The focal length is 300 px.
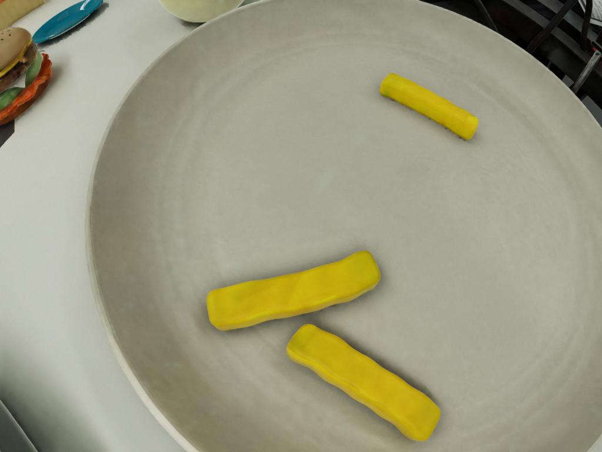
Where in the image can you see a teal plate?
(54,24)

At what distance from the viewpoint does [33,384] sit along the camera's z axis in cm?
8.1

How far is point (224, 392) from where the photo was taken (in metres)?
0.076

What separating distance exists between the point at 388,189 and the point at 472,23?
14.2 cm

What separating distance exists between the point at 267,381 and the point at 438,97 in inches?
5.68

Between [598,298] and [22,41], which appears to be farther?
[22,41]

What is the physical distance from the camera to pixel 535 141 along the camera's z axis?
140 mm

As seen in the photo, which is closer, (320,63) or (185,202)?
(185,202)

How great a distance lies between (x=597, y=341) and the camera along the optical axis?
7.9cm

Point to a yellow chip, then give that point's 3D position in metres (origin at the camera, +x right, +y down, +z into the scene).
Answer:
(411, 90), at (0.054, -0.066, 0.132)

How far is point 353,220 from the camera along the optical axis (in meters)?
0.112

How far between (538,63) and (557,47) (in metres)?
0.110

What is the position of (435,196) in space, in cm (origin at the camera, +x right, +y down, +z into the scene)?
(5.5, -1.2, 11.6)

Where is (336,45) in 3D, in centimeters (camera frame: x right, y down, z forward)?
(2.2, -11.0, 16.3)

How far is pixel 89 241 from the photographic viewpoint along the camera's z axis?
7.2cm

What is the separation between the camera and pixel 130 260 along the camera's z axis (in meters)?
0.085

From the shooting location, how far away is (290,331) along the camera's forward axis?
0.095m

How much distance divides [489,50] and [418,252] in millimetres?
155

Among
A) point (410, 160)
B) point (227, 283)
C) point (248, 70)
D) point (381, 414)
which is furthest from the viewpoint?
point (248, 70)
